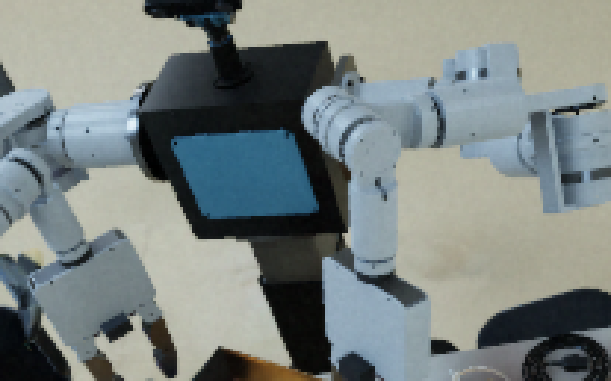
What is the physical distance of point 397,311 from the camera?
1.229 metres

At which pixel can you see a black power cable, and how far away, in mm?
(597, 379), 1660 mm

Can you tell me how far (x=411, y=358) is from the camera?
1252 mm

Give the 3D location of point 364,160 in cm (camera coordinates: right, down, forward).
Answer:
(6.5, -3.2, 118.9)

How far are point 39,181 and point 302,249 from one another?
1.835ft

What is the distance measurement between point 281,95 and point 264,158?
0.121m

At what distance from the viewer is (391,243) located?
1.233 m

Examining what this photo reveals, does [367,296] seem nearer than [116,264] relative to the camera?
Yes

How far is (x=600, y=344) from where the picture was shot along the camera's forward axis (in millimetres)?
1715

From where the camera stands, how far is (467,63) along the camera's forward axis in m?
1.683

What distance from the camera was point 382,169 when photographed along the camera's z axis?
1.204 meters

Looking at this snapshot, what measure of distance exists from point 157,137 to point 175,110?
0.230ft

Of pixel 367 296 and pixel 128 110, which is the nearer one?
pixel 367 296

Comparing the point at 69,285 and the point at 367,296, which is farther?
the point at 69,285

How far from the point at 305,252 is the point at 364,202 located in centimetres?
75.1

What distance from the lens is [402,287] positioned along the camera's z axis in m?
1.248

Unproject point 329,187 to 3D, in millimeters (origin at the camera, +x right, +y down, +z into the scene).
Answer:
(40, -5, 1802)

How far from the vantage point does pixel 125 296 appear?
1.678 metres
